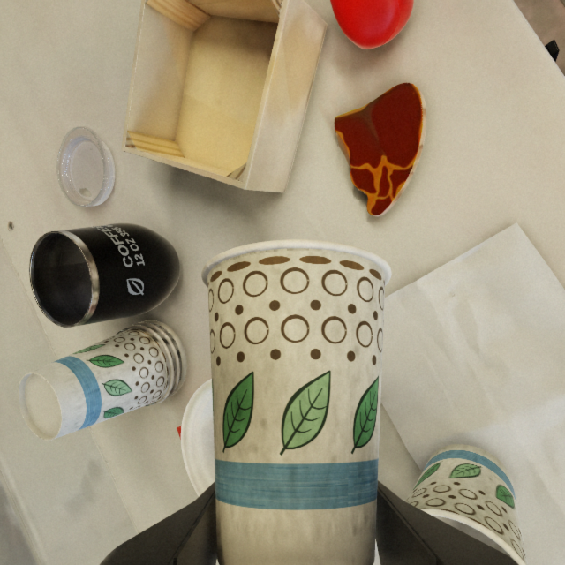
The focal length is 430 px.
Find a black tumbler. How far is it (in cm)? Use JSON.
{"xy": [77, 296], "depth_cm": 40.3}
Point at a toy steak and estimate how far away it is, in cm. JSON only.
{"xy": [386, 155], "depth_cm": 31.4}
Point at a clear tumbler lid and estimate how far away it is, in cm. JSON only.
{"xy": [87, 162], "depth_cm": 47.3}
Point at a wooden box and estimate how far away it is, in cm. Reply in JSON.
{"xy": [254, 60], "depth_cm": 36.2}
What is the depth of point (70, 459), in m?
0.516
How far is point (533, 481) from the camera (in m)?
0.305
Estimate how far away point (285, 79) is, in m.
0.309
